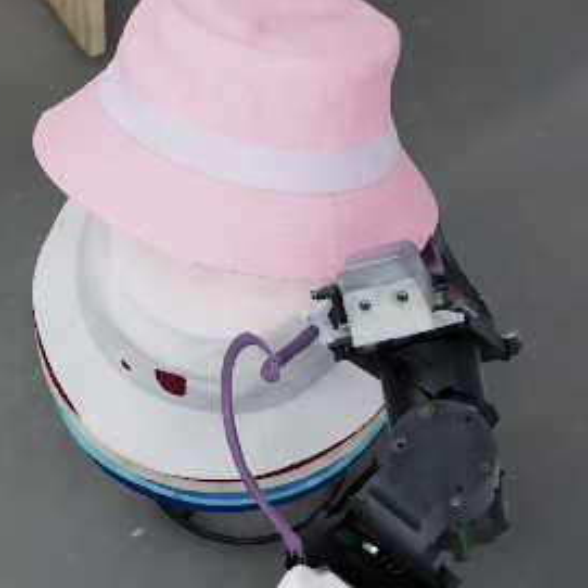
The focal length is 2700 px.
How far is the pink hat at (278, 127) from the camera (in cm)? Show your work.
Physical size ≈ 19.5 cm
Edges: (97, 75), (416, 167)
Size in pixels = √((416 − 97)² + (167 − 75)²) = 332 px
Distance from the camera = focal length × physical size ÷ size in pixels = 2700 × 19.5 ÷ 332 = 158.6 cm
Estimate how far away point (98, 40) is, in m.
2.038
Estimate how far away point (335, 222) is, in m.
1.509
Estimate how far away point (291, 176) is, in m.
1.497
